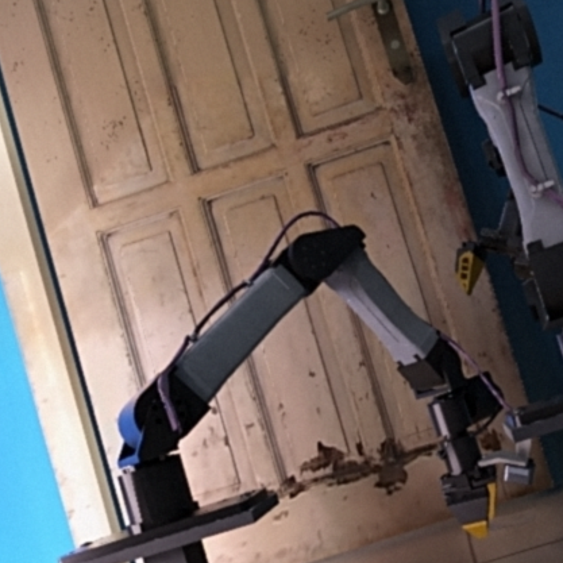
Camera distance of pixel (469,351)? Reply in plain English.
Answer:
Looking through the camera, pixel (469,351) is about 997 millimetres away.
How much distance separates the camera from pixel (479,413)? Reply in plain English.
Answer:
In camera coordinates, pixel (479,413) has a depth of 795 millimetres.
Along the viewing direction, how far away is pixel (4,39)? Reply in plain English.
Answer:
From the lens, pixel (4,39) is about 1357 millimetres away.
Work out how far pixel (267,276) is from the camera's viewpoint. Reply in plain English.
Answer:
In camera coordinates, pixel (267,276) has a depth of 710 millimetres.
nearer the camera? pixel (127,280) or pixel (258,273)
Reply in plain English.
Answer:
Measured from the camera, the closer of pixel (127,280) and pixel (258,273) is pixel (258,273).
